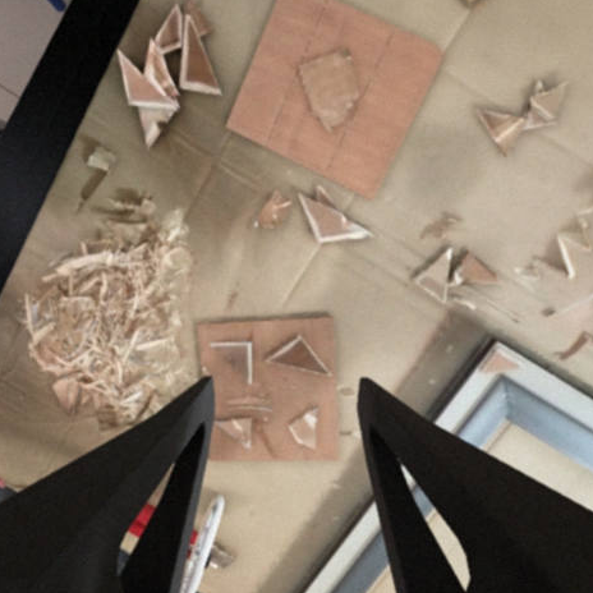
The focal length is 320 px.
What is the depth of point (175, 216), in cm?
27.9
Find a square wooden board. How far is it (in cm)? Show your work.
Pixel: (375, 113)
Endpoints: (360, 102), (409, 125)
Size in the image = sqrt((409 - 360)**2 + (125 - 102)**2) = 54 px
Real size ~ 4.4 cm
Depth = focal length * real size / size in the image = 320 * 4.4 / 54 = 26.1 cm
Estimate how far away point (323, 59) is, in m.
0.25
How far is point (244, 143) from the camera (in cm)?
26.8
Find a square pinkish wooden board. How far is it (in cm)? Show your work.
Pixel: (303, 18)
Endpoints: (254, 53), (297, 71)
Size in the image = sqrt((297 - 254)**2 + (71 - 53)**2) = 47 px
Real size ~ 3.7 cm
Depth = focal length * real size / size in the image = 320 * 3.7 / 47 = 25.2 cm
